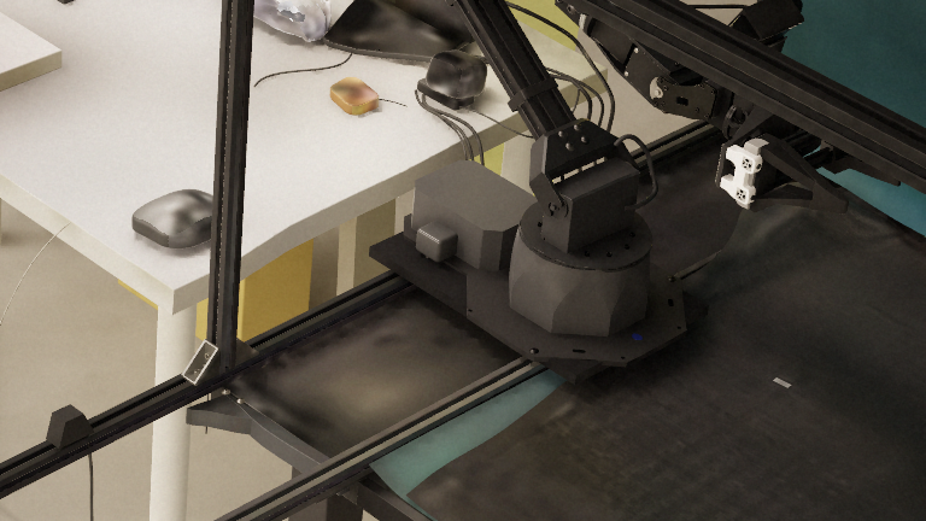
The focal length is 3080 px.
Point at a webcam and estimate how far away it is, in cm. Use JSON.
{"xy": [462, 86], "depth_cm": 322.4}
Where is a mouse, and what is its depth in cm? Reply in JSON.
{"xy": [170, 210], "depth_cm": 296.4}
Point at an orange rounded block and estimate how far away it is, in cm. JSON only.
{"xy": [353, 99], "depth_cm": 321.7}
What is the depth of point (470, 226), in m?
2.880
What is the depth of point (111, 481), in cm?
382.8
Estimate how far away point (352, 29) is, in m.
3.344
